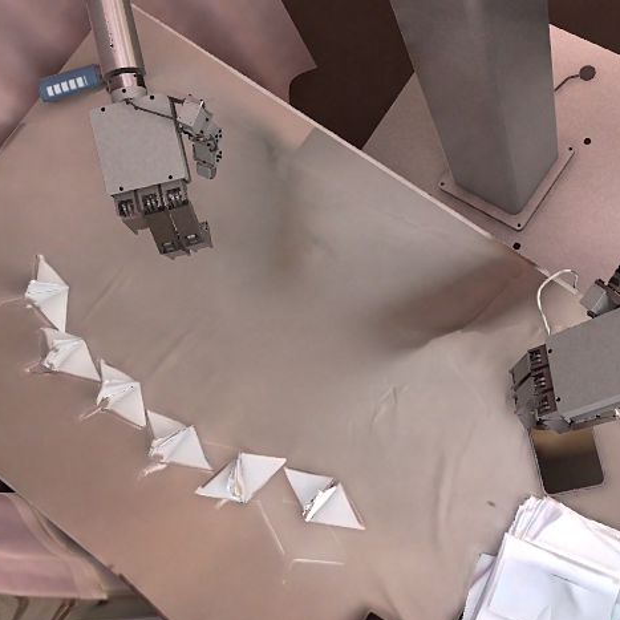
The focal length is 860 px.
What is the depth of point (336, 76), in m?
2.12
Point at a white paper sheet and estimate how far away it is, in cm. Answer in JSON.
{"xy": [535, 590], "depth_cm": 103.1}
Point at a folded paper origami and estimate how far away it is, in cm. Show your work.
Position in the image: (250, 478)
Opposite edges: (228, 462), (254, 493)
Apparent size = √((254 - 228)² + (493 - 462)²) = 40 px
Real size ≈ 5.9 cm
Distance from the camera = focal length · real size / apparent size = 860 · 5.9 / 40 = 126.8 cm
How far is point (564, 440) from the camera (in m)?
1.08
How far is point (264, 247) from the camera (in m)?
1.26
